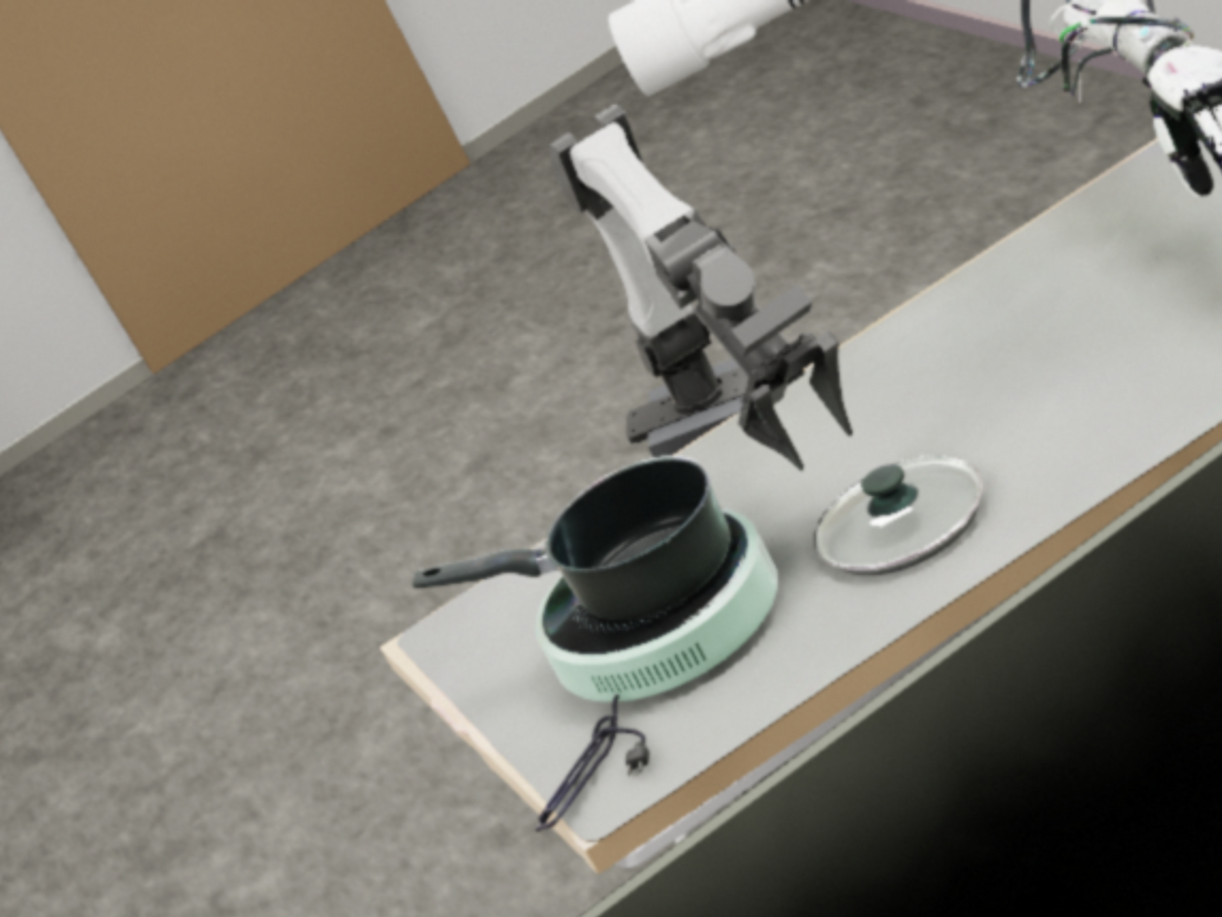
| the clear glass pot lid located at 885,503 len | 0.6ft. |
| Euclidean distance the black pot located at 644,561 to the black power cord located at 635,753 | 0.7ft. |
